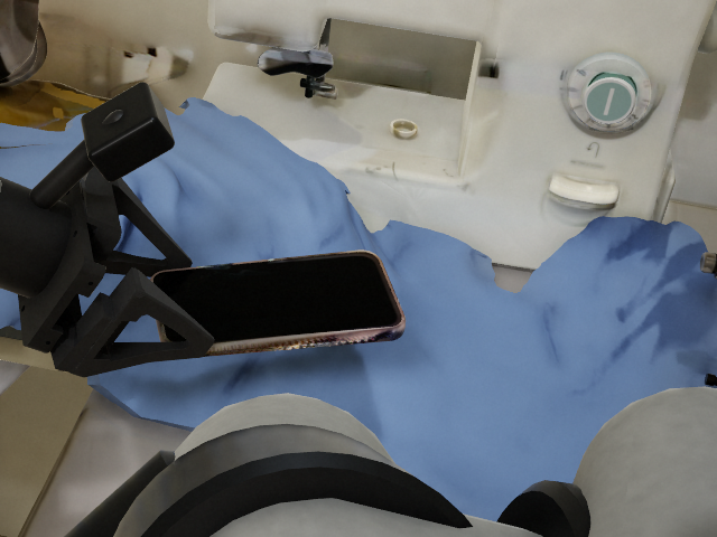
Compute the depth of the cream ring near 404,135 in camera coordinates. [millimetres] 1009 mm
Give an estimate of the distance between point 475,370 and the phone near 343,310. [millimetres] 172 mm
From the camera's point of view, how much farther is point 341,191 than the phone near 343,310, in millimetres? 173 mm
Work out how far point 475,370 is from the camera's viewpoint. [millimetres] 854 mm
